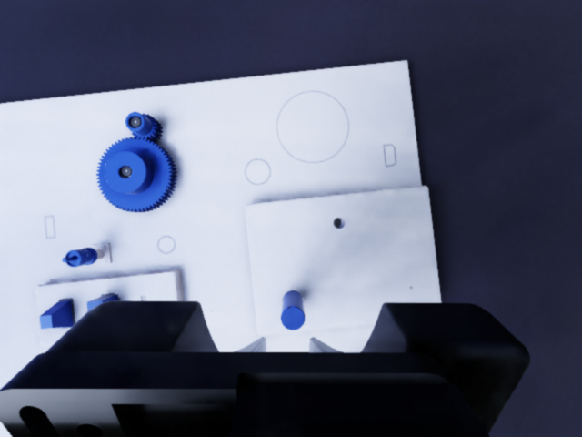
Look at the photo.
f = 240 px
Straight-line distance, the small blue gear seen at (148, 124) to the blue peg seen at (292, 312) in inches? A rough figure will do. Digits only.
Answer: 7
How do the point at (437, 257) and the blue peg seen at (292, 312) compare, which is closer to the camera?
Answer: blue peg seen at (292, 312)
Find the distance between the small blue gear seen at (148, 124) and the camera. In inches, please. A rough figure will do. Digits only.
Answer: 8
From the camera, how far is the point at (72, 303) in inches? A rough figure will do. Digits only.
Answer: 8
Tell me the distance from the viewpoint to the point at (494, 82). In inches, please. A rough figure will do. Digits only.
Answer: 8
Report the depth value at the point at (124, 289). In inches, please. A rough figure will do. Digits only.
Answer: 8
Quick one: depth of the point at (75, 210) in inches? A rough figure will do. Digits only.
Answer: 8
